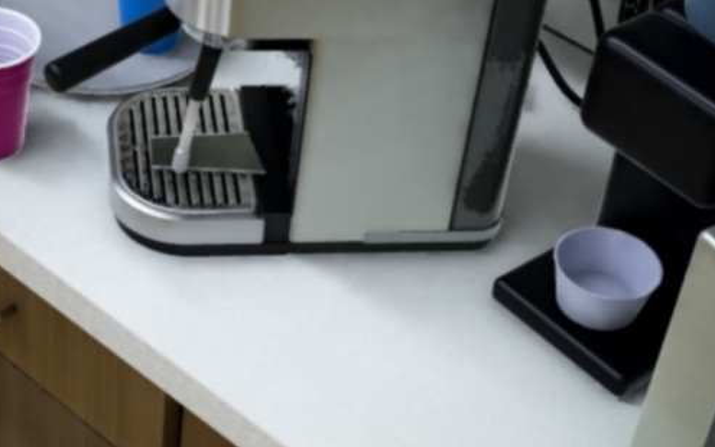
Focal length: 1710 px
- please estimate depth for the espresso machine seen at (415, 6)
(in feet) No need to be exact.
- 4 ft
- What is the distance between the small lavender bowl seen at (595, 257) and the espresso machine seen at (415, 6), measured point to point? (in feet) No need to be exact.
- 1 ft
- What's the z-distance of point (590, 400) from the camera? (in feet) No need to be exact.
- 5 ft
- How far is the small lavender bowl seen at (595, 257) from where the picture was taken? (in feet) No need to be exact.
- 5 ft
